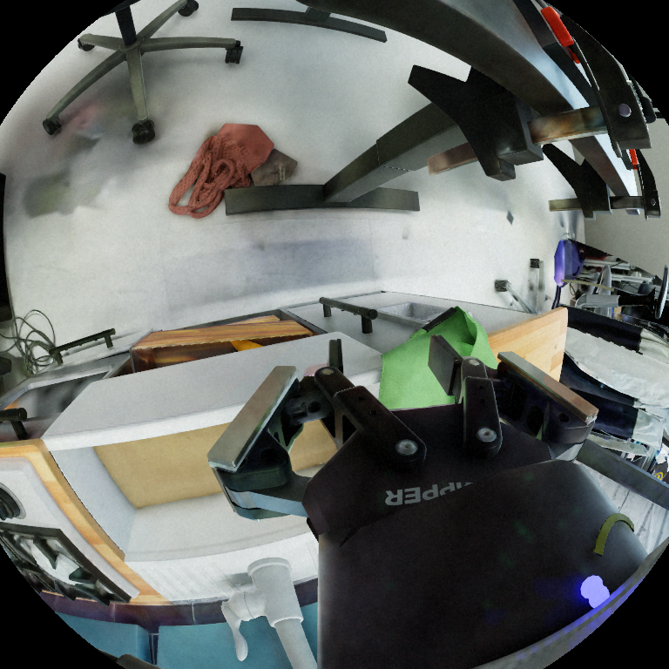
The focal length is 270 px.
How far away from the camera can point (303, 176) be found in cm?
68.6

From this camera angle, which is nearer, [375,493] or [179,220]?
[375,493]

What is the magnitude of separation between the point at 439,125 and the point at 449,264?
2.438ft

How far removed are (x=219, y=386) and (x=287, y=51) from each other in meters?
1.045

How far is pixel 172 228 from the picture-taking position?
0.586 meters

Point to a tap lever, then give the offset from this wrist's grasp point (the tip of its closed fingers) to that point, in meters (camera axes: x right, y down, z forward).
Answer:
[238,609], offset (-0.125, 0.258, -0.014)

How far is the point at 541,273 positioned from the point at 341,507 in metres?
1.558

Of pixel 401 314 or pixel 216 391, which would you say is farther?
pixel 401 314

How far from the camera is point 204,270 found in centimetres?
64.4

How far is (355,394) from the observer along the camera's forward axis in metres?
0.094

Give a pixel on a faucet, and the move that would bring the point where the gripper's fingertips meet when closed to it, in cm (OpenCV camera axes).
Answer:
(289, 634), offset (-7.3, 26.3, -3.5)

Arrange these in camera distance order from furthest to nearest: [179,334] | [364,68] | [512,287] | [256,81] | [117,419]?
[512,287] → [364,68] → [256,81] → [179,334] → [117,419]

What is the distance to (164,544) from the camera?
0.193m

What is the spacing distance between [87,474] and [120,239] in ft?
2.035

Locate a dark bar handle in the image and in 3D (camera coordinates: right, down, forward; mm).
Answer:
(111, 345), at (-483, 24, 449)

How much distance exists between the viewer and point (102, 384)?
0.790 ft

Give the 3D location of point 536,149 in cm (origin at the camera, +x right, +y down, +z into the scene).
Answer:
(12.9, -11.8, 11.1)

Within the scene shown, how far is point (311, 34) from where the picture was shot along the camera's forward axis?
0.545 m

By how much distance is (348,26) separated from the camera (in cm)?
54.9

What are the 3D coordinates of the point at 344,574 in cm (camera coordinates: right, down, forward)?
(0.2, 4.3, 3.5)
